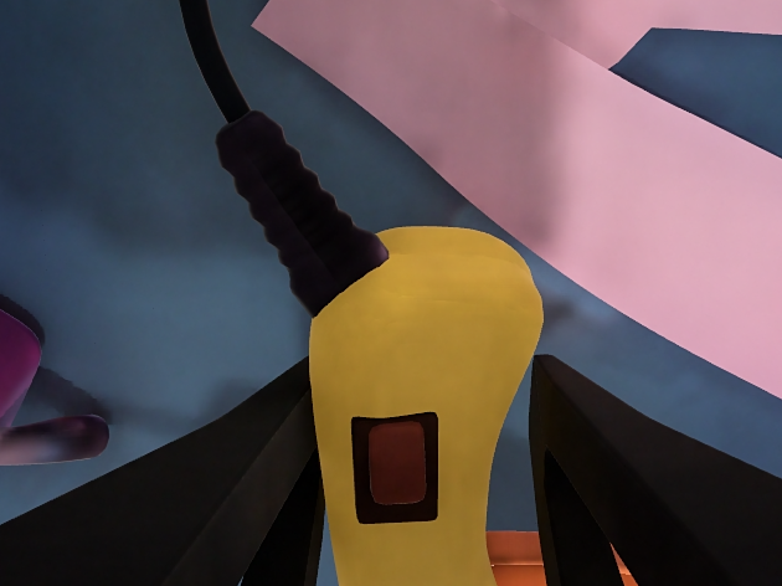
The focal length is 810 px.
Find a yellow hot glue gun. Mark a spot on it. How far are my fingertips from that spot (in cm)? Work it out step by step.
Where the fingertips would meet: at (430, 390), depth ≈ 12.3 cm
Yellow hot glue gun: at (407, 381), depth ≈ 9.3 cm
Forward = object depth − fingertip depth = 9.3 − 12.3 = -3.0 cm
Right of the fingertips ≈ -0.3 cm
Down from the fingertips ≈ -0.7 cm
Distance = √(forward² + right² + down²) = √((-3.0)² + (-0.3)² + (-0.7)²) = 3.1 cm
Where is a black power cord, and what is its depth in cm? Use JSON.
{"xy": [199, 31], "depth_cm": 9.0}
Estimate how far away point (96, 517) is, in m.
0.061
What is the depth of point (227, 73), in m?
0.091
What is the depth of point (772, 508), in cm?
6.3
